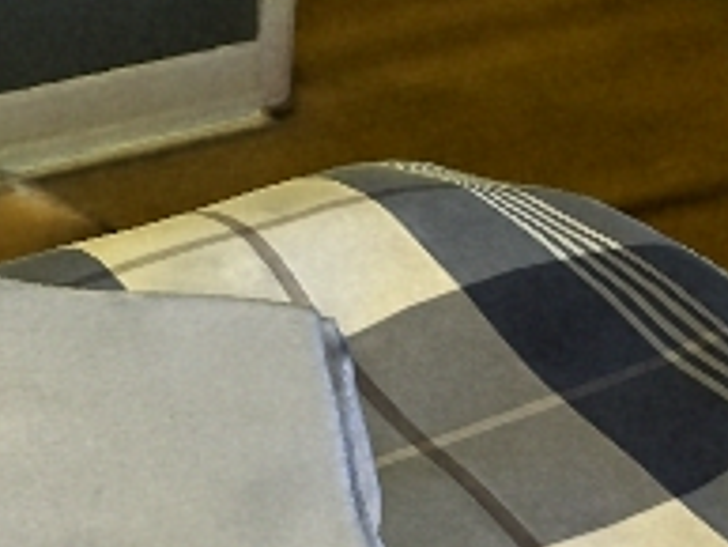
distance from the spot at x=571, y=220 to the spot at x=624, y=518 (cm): 22
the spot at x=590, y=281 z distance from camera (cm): 105
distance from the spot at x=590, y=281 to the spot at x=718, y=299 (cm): 6
